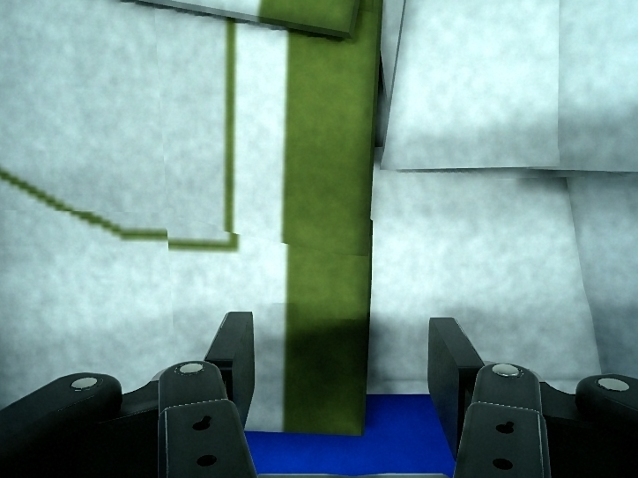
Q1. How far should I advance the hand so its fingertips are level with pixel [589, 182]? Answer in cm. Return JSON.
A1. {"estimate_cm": 0.5}

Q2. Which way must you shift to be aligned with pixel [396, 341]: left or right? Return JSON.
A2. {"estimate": "right"}

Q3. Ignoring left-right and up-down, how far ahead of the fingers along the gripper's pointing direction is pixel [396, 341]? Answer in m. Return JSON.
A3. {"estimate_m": 0.020}

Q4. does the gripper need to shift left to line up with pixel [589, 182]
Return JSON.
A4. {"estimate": false}

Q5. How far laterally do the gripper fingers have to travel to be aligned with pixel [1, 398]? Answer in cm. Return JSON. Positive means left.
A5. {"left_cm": 11.4}

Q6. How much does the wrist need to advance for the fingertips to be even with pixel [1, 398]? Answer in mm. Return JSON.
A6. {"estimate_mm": 20}

